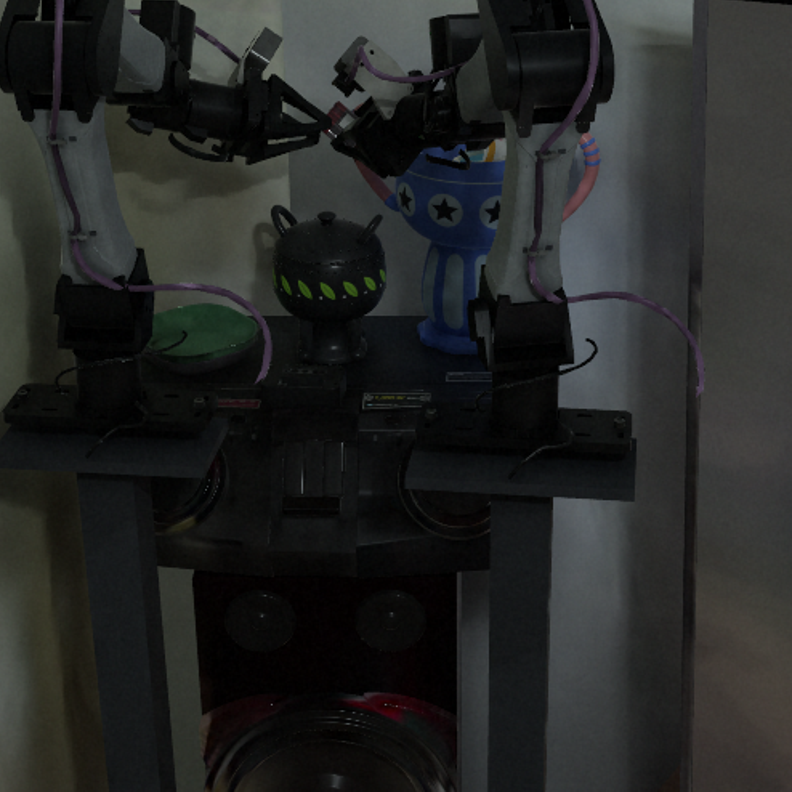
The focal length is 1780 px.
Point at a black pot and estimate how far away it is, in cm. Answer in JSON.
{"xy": [310, 295], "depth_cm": 197.3}
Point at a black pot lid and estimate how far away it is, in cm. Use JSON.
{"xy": [353, 246], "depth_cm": 197.4}
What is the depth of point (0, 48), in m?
1.499
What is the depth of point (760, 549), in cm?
179.1
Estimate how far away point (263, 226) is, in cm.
215.0
